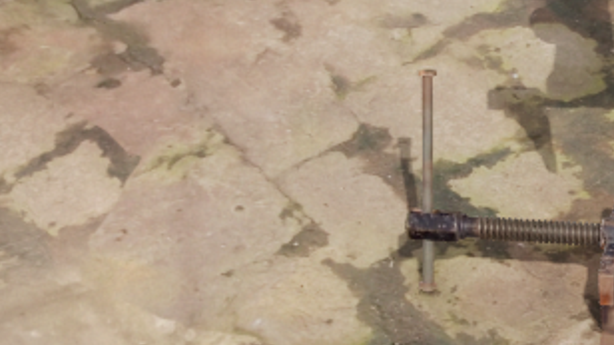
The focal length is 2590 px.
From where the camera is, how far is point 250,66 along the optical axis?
2507mm

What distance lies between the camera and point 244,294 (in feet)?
7.412

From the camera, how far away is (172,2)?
8.569ft

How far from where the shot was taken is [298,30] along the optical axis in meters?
2.544

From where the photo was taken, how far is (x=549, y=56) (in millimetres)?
2476

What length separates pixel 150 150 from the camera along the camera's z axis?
7.964ft

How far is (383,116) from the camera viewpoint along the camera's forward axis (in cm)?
242.6

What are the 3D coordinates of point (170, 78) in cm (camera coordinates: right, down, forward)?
(-13.1, -9.0, 250.9)

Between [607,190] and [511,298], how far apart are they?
0.163 m

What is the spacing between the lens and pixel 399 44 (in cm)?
250.9

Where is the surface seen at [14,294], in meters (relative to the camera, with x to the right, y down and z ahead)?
(-0.257, 0.107, 2.294)

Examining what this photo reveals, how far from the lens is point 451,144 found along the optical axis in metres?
2.386

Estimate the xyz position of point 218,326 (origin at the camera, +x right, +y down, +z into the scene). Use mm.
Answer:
(-76, 132, 2230)
